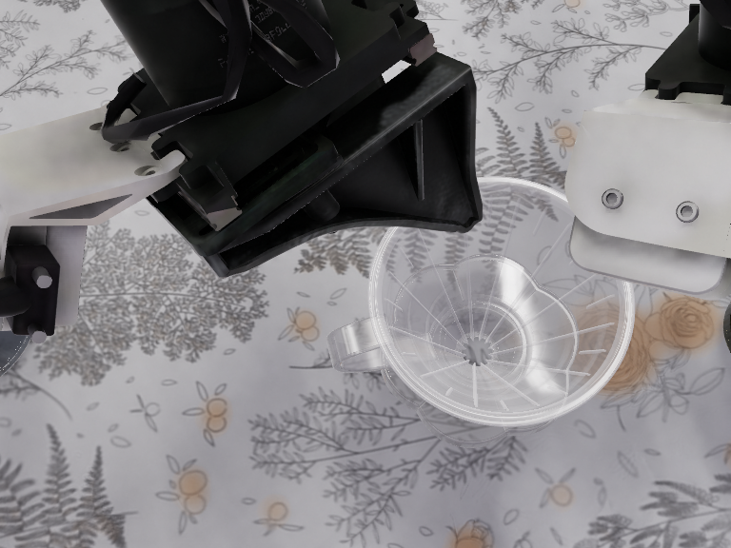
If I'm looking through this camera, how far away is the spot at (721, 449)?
Somewhere near 37.0 centimetres.

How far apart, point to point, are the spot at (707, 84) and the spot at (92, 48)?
Somewhere around 35.8 centimetres.

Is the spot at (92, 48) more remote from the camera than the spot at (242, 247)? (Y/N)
Y

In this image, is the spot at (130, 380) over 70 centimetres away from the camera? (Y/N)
N

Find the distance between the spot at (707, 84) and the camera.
24.3 centimetres.

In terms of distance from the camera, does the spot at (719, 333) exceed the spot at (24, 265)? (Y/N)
Y

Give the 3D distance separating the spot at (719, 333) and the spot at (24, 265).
Straight line: 32.7 centimetres.

